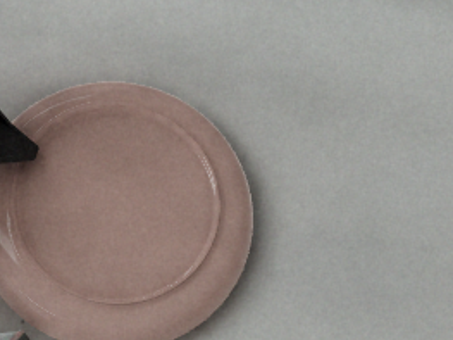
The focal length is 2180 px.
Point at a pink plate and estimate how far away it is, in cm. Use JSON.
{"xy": [117, 216], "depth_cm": 151.6}
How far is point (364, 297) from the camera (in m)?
1.54
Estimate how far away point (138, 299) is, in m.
1.50
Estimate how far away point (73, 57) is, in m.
1.58
